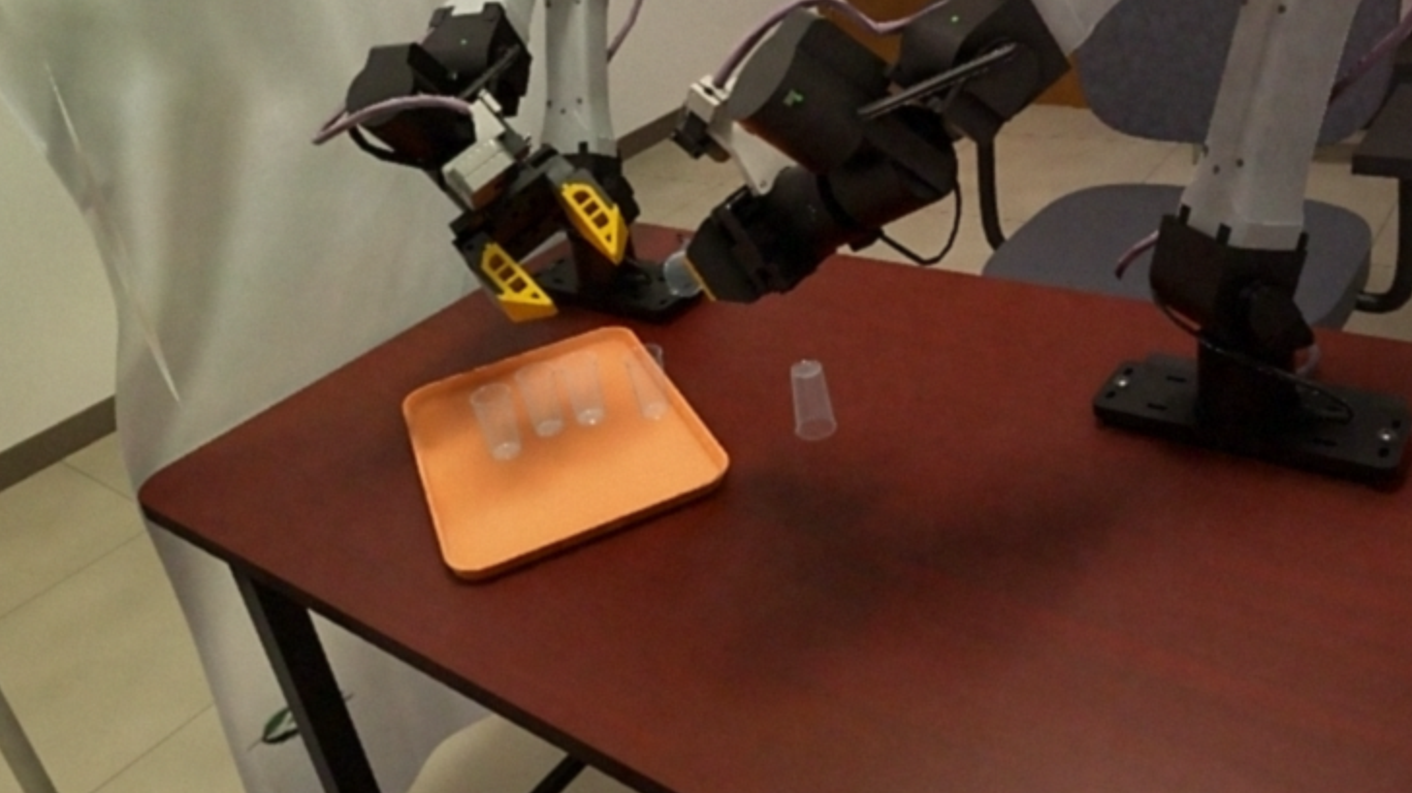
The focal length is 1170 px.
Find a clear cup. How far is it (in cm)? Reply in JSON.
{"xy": [497, 433], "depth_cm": 92.3}
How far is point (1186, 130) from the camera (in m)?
1.79
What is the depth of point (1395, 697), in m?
0.60
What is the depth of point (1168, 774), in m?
0.58
